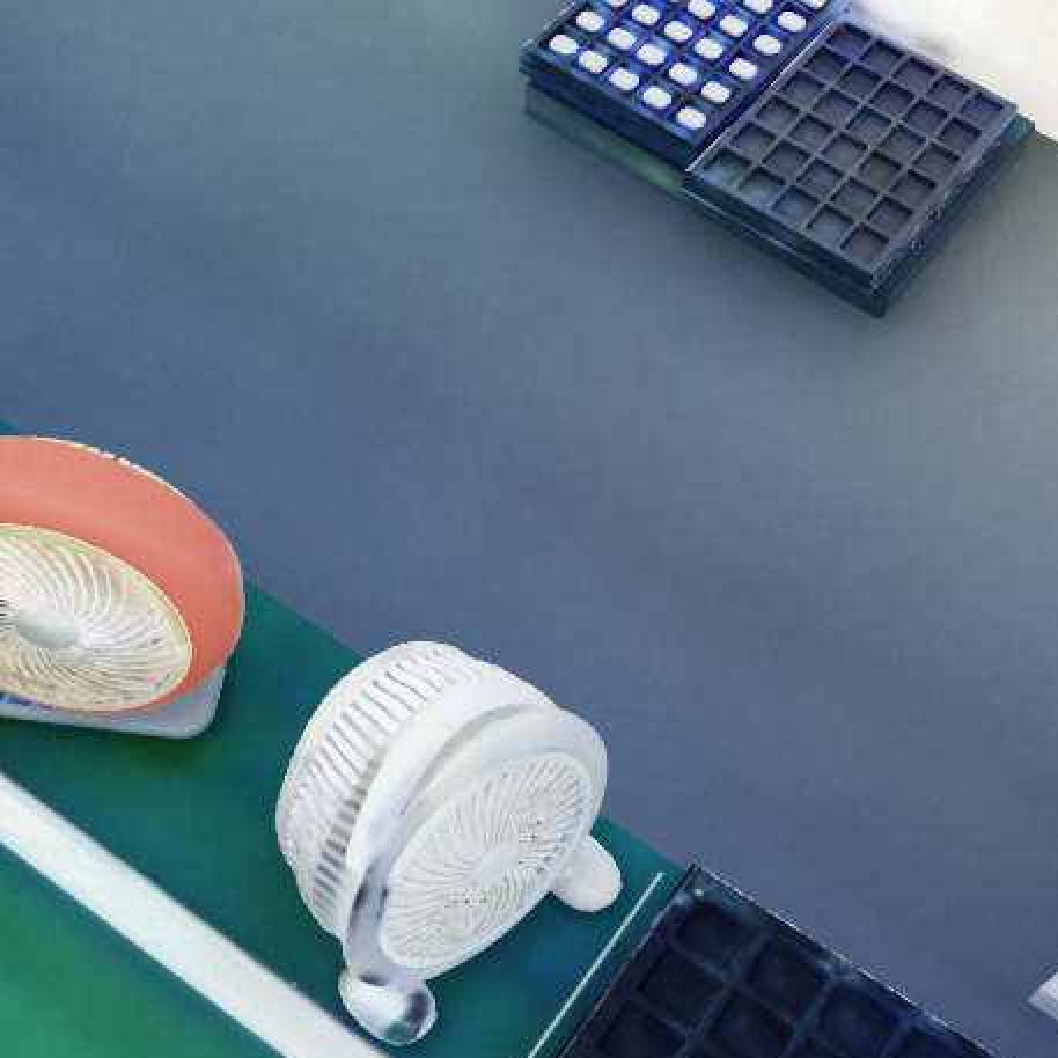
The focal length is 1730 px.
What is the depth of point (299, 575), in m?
2.30
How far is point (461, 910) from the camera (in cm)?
117.2
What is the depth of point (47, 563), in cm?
116.2
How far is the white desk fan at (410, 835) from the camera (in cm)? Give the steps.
Physical size ≈ 22.1 cm
Opposite edges: (310, 907), (579, 717)
Size in pixels = √((579 - 310)² + (907 - 717)²) = 329 px
Distance = focal length · physical size / size in pixels = 1730 · 22.1 / 329 = 116.2 cm
